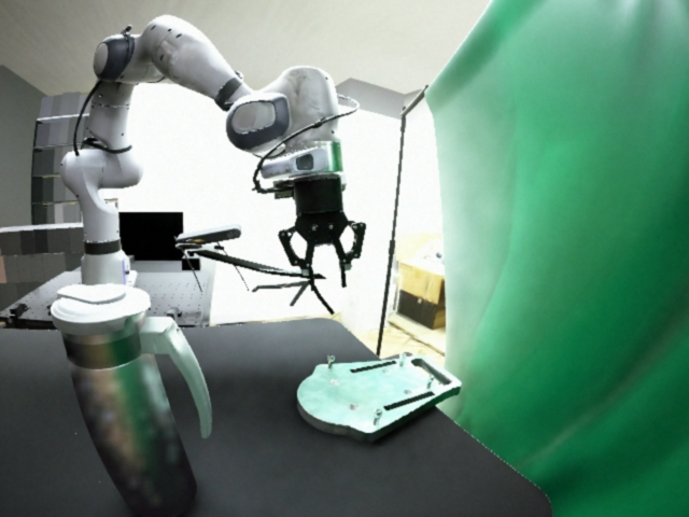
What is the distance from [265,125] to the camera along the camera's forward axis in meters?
0.40

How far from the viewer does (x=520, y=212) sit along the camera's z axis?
1.358 ft

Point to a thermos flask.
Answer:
[120,378]

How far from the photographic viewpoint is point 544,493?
0.802 ft

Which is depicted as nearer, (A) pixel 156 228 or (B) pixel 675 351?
(B) pixel 675 351

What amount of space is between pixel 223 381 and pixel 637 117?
2.143ft

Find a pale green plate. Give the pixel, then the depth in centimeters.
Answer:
[405, 399], 44.0 centimeters

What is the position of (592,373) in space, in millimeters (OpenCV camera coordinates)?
(261, 120, 231)

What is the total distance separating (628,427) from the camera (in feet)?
0.53

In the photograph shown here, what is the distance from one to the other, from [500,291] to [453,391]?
0.19 m

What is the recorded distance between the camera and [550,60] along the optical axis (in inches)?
11.24

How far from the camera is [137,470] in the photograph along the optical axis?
17.6 cm

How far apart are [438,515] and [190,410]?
36.7cm

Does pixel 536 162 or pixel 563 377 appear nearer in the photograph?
pixel 563 377

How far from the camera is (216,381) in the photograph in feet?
1.53

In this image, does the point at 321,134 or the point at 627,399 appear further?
the point at 321,134

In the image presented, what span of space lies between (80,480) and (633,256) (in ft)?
2.04

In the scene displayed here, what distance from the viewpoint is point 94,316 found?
156 mm

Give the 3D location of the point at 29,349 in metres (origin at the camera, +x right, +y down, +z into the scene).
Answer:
(-0.672, 0.194, 0.382)

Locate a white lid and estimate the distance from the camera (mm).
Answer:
[74, 304], 160 mm
